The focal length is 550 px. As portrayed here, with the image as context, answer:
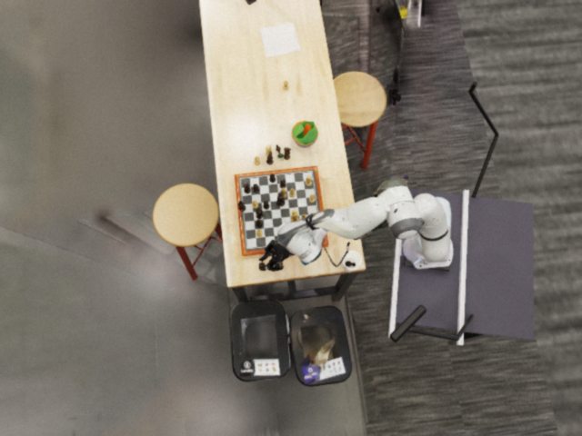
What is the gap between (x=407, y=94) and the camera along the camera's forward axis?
3.728m

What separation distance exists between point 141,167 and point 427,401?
2.263m

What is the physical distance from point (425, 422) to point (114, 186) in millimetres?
2361

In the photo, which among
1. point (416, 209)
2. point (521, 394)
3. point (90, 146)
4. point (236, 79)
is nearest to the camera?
point (416, 209)

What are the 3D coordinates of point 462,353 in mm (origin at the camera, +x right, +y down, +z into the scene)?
(1008, 799, 3232)

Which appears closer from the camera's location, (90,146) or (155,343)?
(155,343)

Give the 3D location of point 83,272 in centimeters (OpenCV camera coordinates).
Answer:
(-126.2, 33.4, 334.0)

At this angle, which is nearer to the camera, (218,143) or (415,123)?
(218,143)

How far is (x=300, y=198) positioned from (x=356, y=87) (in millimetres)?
877

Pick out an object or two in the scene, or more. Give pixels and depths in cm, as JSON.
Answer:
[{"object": "stool", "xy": [356, 102], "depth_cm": 294.8}, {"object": "white paper sheet", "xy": [274, 43], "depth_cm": 268.4}, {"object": "bowl", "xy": [297, 133], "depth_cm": 245.8}, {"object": "black bin", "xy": [255, 366], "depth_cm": 268.2}]

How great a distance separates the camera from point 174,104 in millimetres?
3681

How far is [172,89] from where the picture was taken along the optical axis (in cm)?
371.5

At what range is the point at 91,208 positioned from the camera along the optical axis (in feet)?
11.354

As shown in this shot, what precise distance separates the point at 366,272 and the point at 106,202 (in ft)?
5.540

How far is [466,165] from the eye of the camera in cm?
358.2

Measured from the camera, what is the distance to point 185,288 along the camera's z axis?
332.2 cm

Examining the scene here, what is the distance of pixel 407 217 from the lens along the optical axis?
185.2 cm

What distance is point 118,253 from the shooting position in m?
3.378
